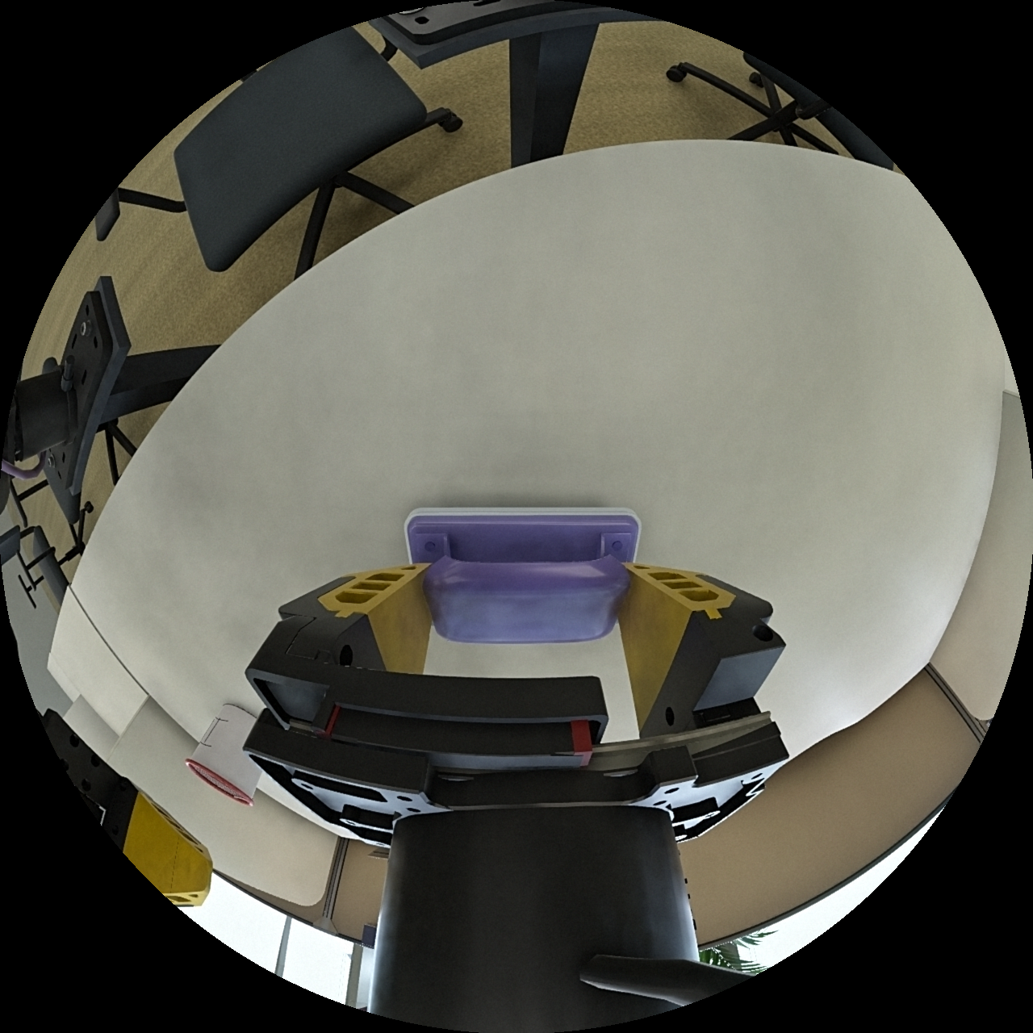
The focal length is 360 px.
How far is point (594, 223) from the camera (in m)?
0.122
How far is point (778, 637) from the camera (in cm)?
6.5
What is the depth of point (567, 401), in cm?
15.9
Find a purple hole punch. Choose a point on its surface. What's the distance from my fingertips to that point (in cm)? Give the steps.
Where the fingertips would meet: at (525, 576), depth ≈ 14.1 cm
Purple hole punch: at (515, 590), depth ≈ 11.3 cm
Forward = object depth − fingertip depth = 11.3 − 14.1 = -2.8 cm
Right of the fingertips ≈ -0.4 cm
Down from the fingertips ≈ 0.0 cm
Distance = √(forward² + right² + down²) = √((-2.8)² + (-0.4)² + 0.0²) = 2.8 cm
